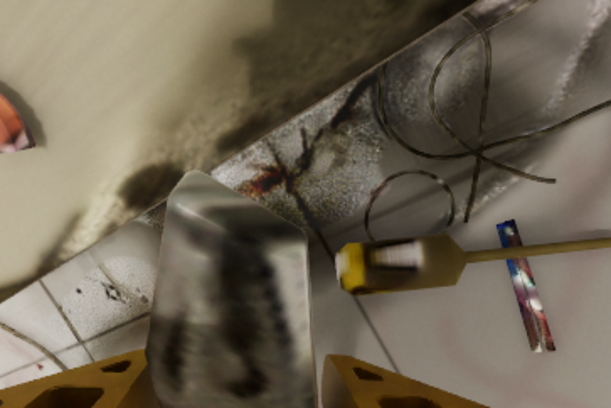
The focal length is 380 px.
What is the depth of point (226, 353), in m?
0.07
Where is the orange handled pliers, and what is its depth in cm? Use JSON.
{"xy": [221, 344], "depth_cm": 7.3}
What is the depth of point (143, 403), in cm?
8.3
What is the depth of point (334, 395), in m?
0.09
